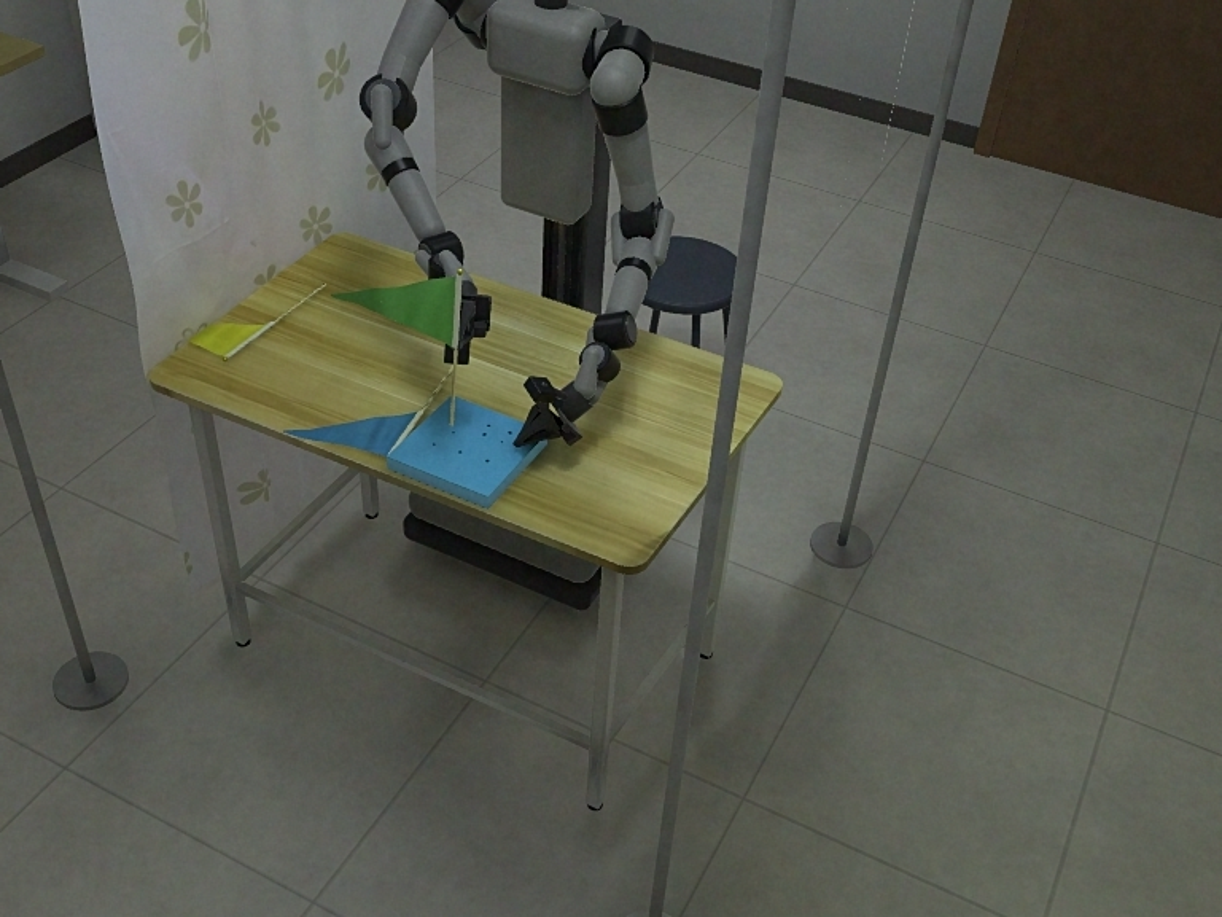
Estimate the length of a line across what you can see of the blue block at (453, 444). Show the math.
Physical span ≈ 20.2 cm
Opposite edges: (415, 429), (521, 472)
Apparent span = √((521 - 415)² + (472 - 429)²) = 114 px
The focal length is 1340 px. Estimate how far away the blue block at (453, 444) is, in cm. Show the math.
Depth = focal length × physical span / apparent span = 1340 × 20.2 / 114 = 237.4 cm
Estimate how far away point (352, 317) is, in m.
2.582
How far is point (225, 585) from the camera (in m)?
2.787
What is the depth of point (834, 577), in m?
3.164
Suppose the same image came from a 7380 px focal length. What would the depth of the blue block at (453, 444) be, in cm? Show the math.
Depth = focal length × physical span / apparent span = 7380 × 20.2 / 114 = 1307.7 cm
